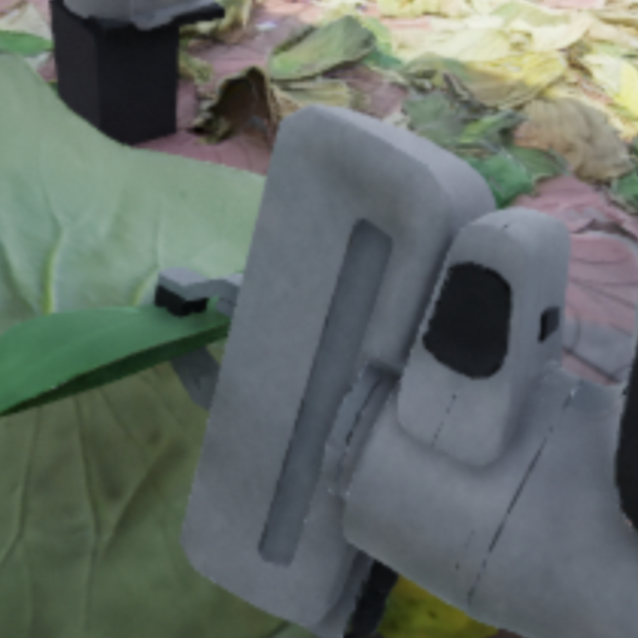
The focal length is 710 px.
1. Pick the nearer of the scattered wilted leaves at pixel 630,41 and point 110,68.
Going with point 110,68.
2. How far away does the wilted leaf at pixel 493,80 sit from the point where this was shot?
Around 146.0 centimeters.
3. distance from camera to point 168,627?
Close to 50.4 centimeters.
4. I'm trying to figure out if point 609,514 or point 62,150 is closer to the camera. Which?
It looks like point 609,514 is nearer.
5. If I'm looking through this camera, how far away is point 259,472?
It's 27.5 centimeters away.
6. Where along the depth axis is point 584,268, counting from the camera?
Depth: 110.6 centimeters.
